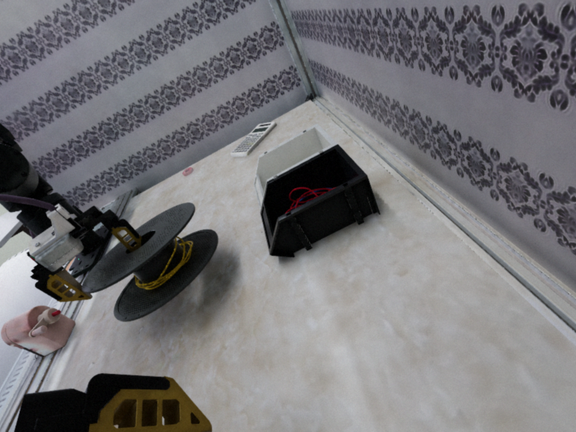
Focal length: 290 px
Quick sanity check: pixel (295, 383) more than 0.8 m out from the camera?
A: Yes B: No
B
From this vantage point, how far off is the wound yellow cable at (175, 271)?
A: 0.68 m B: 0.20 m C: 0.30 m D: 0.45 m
D
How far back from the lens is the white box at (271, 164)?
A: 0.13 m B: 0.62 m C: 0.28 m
B
